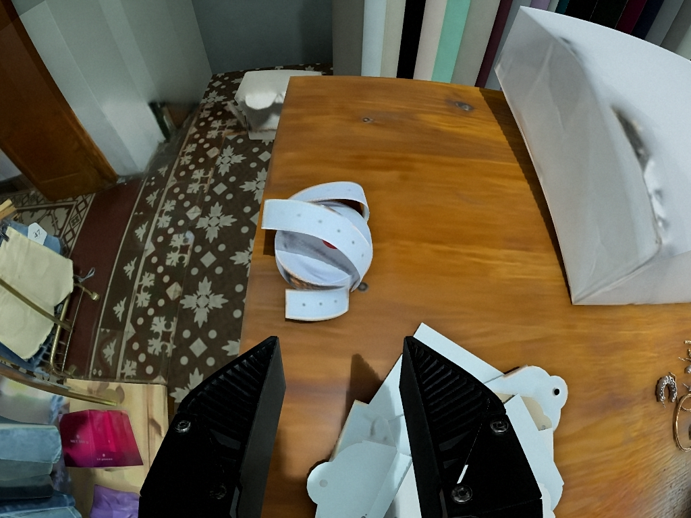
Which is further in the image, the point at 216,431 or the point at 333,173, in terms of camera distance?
the point at 333,173

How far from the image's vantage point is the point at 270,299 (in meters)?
0.233

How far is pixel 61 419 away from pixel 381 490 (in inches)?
43.24

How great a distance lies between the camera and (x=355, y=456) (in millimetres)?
177

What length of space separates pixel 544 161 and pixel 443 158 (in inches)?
3.76

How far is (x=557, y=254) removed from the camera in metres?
0.252

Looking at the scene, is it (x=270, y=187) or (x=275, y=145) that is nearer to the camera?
(x=270, y=187)

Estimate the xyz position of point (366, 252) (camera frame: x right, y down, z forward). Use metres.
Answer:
(0.013, -0.004, 0.211)

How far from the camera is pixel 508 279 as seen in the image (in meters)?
0.241

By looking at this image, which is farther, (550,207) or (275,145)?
(275,145)

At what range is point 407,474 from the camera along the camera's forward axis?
163 mm

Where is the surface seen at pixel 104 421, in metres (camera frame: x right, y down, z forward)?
(-0.748, 0.504, 0.770)

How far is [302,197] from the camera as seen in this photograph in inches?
9.68

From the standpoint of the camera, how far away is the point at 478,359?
0.688ft

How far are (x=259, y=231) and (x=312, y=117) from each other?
142 millimetres

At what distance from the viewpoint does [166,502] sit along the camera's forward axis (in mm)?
56

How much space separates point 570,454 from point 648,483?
0.350 ft
